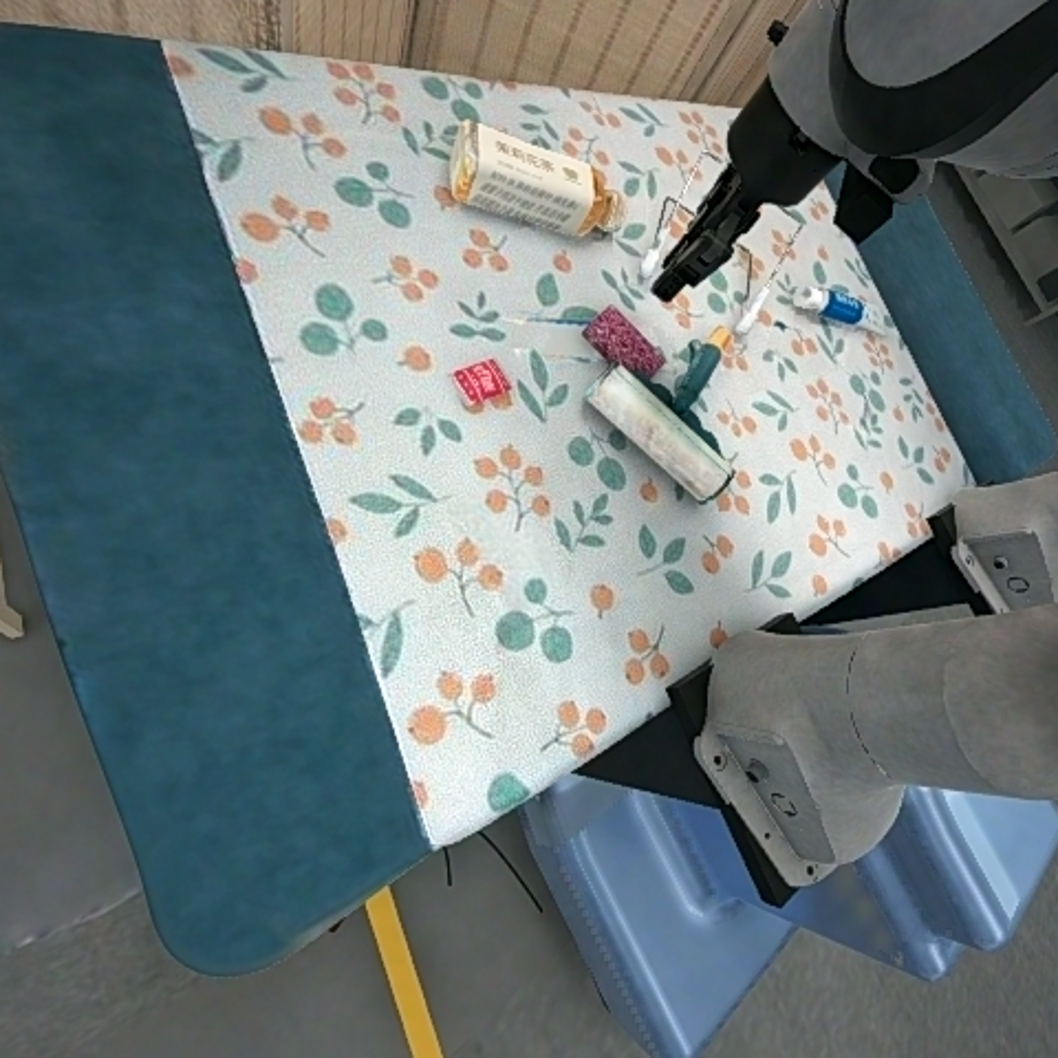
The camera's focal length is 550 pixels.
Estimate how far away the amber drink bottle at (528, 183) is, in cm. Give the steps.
Physical span ≈ 17.3 cm
Endpoints: (452, 155), (610, 214)
Span in the image = √((610 - 452)² + (214 - 155)²) = 169 px
Depth = focal length · physical span / span in the image = 550 · 17.3 / 169 = 56.3 cm
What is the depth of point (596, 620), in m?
0.492
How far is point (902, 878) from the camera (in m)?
0.605
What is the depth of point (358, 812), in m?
0.374
